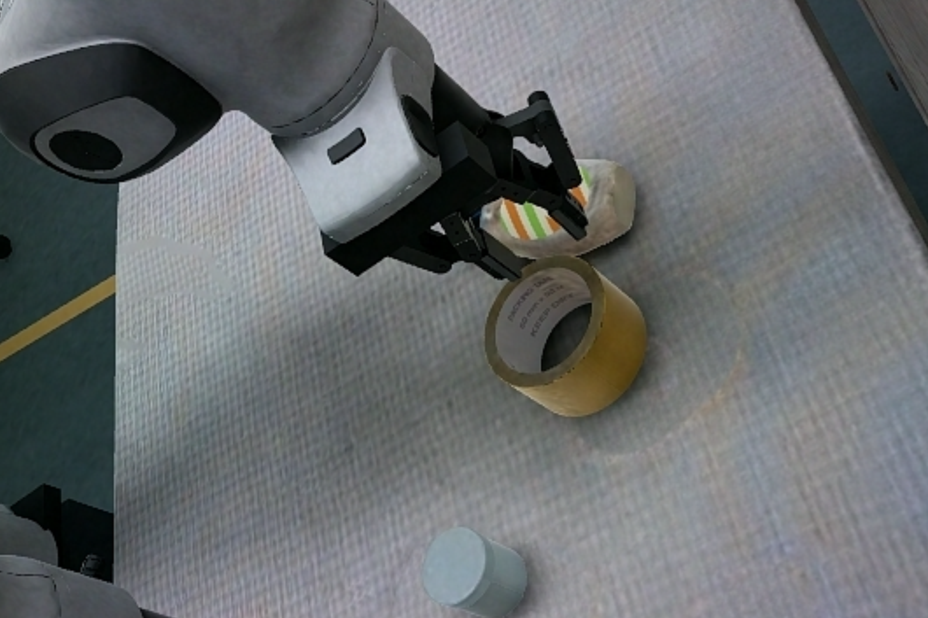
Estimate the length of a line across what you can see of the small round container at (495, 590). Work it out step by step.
Physical size: about 4.5 cm
Endpoints: (485, 617), (512, 551)
Apparent size = sqrt((512 - 485)^2 + (617 - 551)^2) = 71 px
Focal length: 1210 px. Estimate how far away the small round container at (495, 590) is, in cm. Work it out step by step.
Depth = focal length * physical size / apparent size = 1210 * 4.5 / 71 = 76.7 cm
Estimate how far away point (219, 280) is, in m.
1.10
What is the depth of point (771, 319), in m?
0.77
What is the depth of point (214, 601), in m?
0.93
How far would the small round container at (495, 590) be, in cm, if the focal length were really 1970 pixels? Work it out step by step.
Depth = focal length * physical size / apparent size = 1970 * 4.5 / 71 = 124.9 cm
